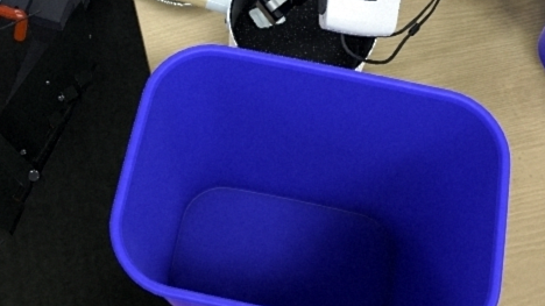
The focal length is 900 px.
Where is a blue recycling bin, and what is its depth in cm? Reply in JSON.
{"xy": [260, 146], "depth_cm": 86.5}
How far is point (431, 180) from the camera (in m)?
0.827
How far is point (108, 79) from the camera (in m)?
1.807
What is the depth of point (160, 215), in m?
0.827
